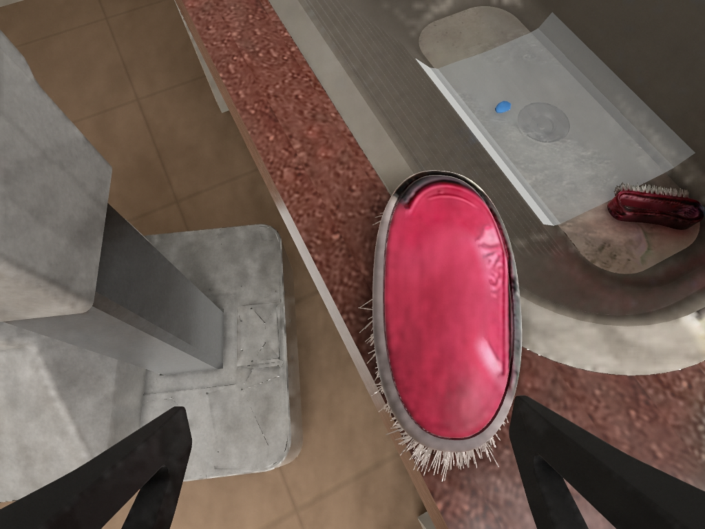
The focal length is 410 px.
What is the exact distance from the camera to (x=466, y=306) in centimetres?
18.1

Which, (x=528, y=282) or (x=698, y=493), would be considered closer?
(x=698, y=493)

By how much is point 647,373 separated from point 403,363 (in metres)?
0.129

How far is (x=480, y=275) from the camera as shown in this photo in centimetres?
18.7

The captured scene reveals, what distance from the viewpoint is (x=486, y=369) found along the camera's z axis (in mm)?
173

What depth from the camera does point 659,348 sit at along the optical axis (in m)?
0.209

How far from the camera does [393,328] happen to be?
18.2 centimetres

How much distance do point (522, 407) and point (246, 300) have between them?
79.2 centimetres

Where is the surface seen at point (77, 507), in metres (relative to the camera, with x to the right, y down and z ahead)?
(-0.047, 0.041, 0.070)

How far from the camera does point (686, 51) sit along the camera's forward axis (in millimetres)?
461

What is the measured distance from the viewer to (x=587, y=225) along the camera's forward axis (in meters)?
0.488

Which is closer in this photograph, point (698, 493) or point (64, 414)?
point (698, 493)

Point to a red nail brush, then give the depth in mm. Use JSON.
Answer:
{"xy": [657, 211], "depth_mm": 472}

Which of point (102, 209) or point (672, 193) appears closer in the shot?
point (102, 209)

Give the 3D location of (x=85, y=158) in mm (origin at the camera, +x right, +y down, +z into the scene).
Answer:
(-251, -100, 387)

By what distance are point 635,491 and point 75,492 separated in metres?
0.093

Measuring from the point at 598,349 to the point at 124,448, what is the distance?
0.698 feet

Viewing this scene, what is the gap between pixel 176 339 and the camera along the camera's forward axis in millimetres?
598
